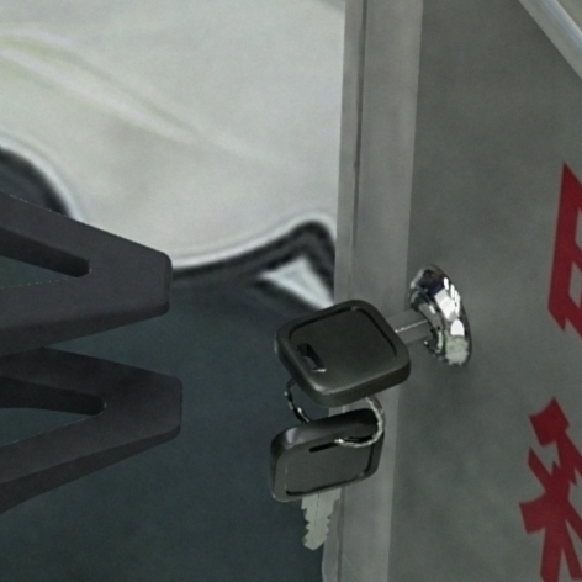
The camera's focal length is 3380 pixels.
Range to point (158, 85)? -> 890mm.
What is the true 3D distance from the dark grey keys at (345, 456) to point (331, 62)? -> 263mm.
From the camera's point of view, how much farther is point (143, 336) than the dark grey keys at (345, 456)? -> 180mm.
the camera and point (331, 62) more than 510mm apart? -> Yes.
So how far away from us is point (327, 153) in this picture? -> 874mm.
What's the z-distance of point (491, 138) from the camera? -> 596mm.
